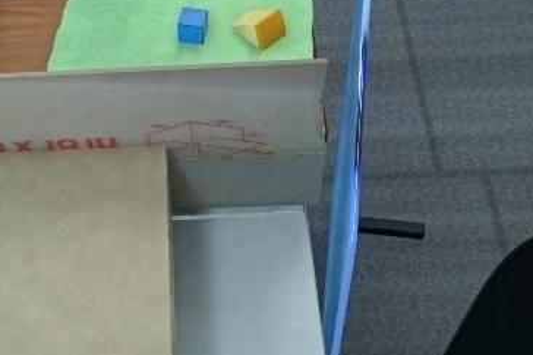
Estimate the distance from the camera to the blue cube. Use inches. Leave out the unit.
Answer:
46.4
teleop here, will the yellow block seen at x=265, y=21 fit between the pads at 3.8 in open? Reply YES or NO.
Answer:
YES
Compute the depth of the yellow block seen at x=265, y=21 in camera coordinates. Use inches. Leave out the unit.
Answer:
45.8
